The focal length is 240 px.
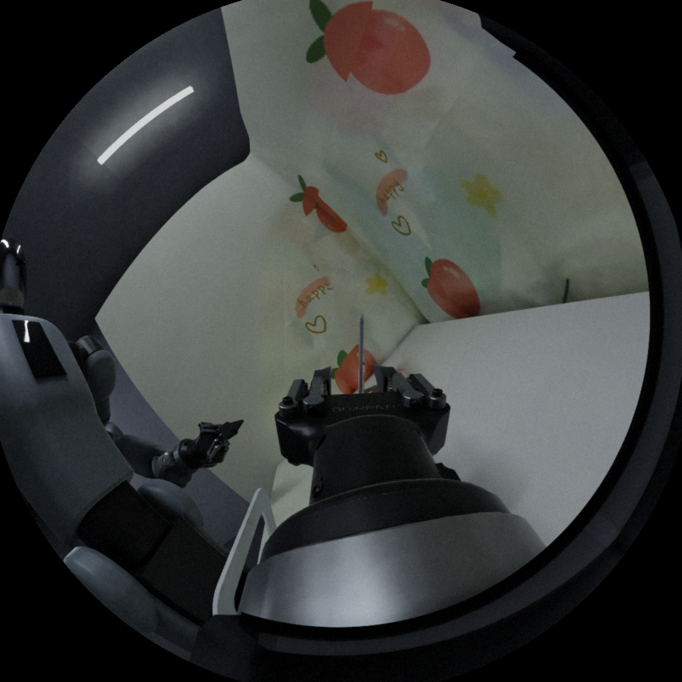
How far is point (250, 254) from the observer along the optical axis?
2.148 feet

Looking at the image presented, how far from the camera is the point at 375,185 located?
450 millimetres

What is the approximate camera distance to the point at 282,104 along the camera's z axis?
14.05 inches

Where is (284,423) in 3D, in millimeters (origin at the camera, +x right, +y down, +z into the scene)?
(-27, 39, 111)

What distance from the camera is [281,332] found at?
0.672 meters

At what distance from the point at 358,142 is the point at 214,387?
0.720 metres

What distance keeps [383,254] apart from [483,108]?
48.6 cm

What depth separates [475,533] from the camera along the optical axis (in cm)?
2.5

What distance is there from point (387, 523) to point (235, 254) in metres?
0.751

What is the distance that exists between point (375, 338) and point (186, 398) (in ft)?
1.999

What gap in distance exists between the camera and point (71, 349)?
0.277 meters

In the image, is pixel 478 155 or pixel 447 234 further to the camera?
pixel 447 234

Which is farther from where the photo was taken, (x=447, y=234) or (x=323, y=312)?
(x=323, y=312)

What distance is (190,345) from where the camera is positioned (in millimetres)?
634

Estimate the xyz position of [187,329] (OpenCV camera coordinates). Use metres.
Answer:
(-0.459, -0.035, 0.633)

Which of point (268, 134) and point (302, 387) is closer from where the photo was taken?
point (302, 387)

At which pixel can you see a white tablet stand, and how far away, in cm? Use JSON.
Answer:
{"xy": [226, 588], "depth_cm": 8.1}

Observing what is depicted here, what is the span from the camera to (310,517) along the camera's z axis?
39mm
